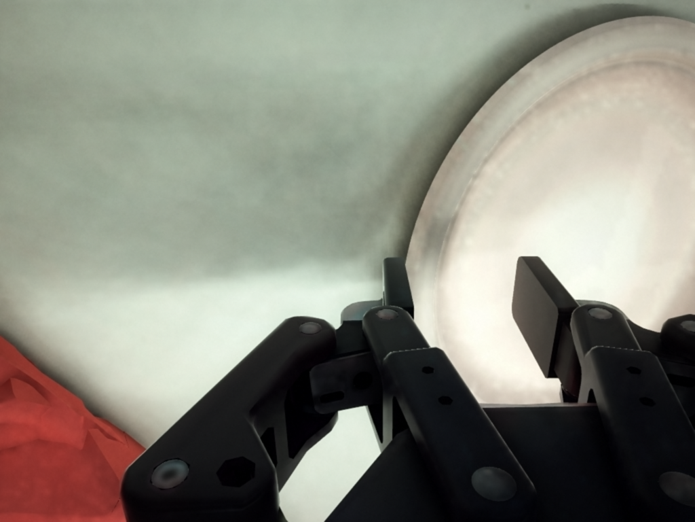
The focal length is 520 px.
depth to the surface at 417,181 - 18cm
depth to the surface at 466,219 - 19cm
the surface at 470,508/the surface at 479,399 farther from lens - the surface at 479,399
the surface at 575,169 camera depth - 20cm
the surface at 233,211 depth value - 16cm
